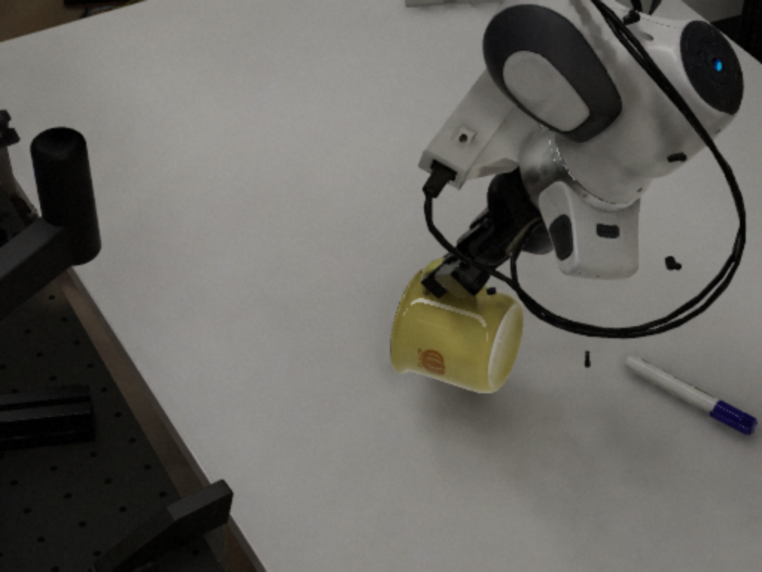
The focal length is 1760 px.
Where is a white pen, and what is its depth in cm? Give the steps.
Pixel: (671, 382)
Edges: (626, 360), (714, 406)
Apparent size = sqrt((714 - 626)^2 + (406 - 360)^2) = 99 px
Physical size ≈ 9.2 cm
Distance = focal length * physical size / apparent size = 1760 * 9.2 / 99 = 163.6 cm
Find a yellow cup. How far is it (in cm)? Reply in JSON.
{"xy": [475, 355], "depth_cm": 146.6}
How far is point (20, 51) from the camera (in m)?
1.997
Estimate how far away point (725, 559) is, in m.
1.426
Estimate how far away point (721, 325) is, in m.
1.637
